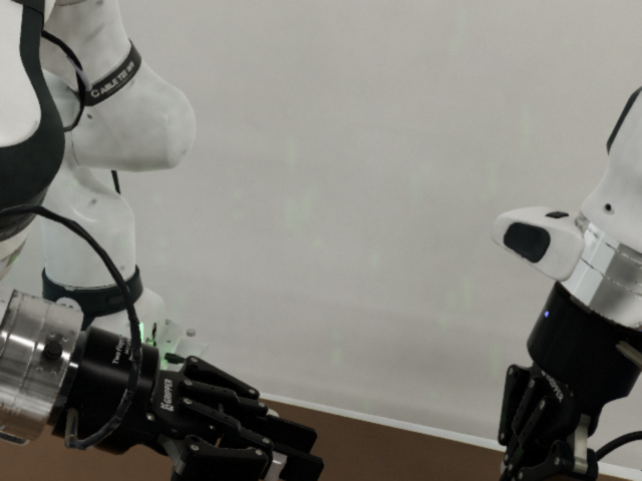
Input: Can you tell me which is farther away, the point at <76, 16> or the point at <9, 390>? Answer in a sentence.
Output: Depth comparison of the point at <76, 16> and the point at <9, 390>: the farther is the point at <76, 16>.
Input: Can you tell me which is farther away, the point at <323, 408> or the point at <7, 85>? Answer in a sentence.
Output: Depth comparison of the point at <323, 408> and the point at <7, 85>: the farther is the point at <323, 408>.
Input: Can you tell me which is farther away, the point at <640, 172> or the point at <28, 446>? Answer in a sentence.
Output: Depth comparison of the point at <640, 172> and the point at <28, 446>: the farther is the point at <28, 446>.
